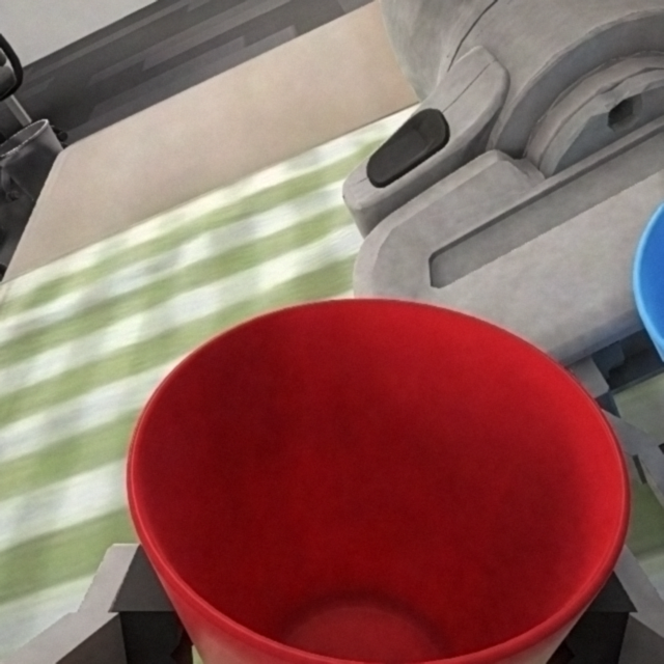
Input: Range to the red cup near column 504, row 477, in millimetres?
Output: 115mm or so.
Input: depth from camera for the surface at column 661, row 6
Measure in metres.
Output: I'd estimate 0.184m.
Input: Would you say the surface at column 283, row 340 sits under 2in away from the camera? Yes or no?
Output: no
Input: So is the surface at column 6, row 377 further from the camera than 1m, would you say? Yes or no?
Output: no
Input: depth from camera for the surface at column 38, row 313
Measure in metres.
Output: The depth is 0.521m.
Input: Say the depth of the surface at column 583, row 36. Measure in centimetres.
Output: 18.4cm, roughly.
